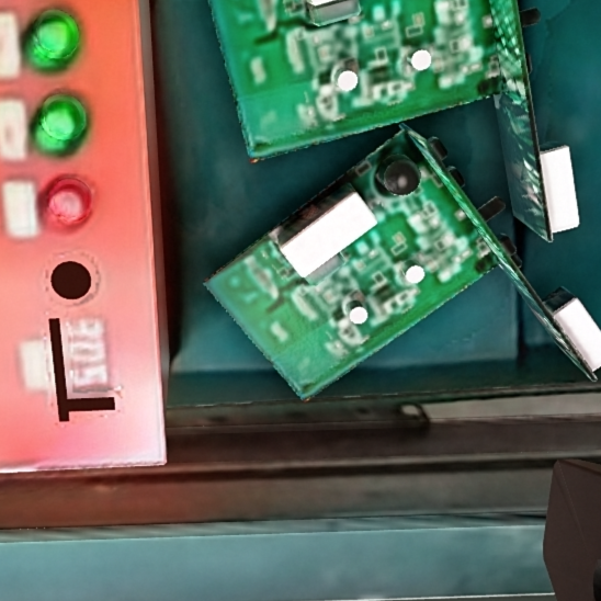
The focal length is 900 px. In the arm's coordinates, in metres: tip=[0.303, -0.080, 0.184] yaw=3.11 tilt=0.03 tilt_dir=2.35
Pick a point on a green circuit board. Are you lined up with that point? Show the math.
Green circuit board: pixel (415, 237)
Spot straight below the gripper: (194, 173)
Error right in the image ≈ 0.073 m
Error up in the image ≈ -0.020 m
Image right, in the arm's axes = (cos(yaw), sin(yaw)) = (cos(3.11), sin(3.11)) = (-1.000, 0.032)
Image up, in the arm's axes = (-sin(yaw), cos(yaw)) = (-0.032, -1.000)
Move = error right × image right + error up × image up = 0.073 × (-1.000, 0.032) + (-0.020) × (-0.032, -1.000) = (-0.072, 0.022) m
Goal = tip + move = (0.303, -0.080) + (-0.072, 0.022) = (0.231, -0.058) m
Distance to move = √((-0.072)² + 0.022²) = 0.075 m
Lined up (within 0.02 m)? 0.075 ≥ 0.02, so no
